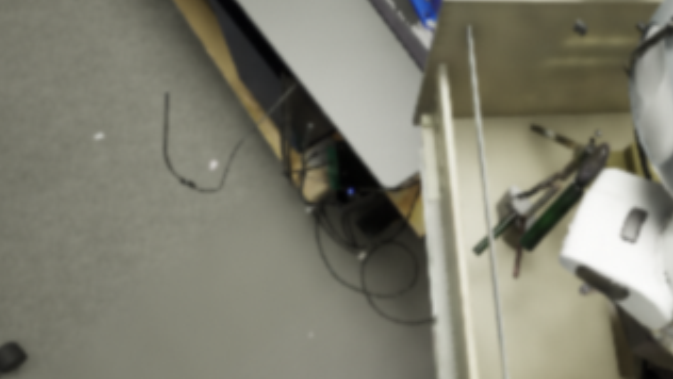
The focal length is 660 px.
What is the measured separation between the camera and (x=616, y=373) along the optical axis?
73.2 centimetres

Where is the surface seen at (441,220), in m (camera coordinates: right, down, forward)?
(0.121, 0.036, 0.752)

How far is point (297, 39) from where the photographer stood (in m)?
1.150

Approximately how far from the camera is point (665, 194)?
0.336 metres

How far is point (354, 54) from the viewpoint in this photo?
114.1 cm

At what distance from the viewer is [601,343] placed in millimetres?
742

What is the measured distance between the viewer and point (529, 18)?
1.905ft

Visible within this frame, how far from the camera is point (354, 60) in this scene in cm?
113.8

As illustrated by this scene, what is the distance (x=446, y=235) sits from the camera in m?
0.725

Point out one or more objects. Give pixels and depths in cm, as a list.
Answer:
- dark rod [582, 156]: 59.8 cm
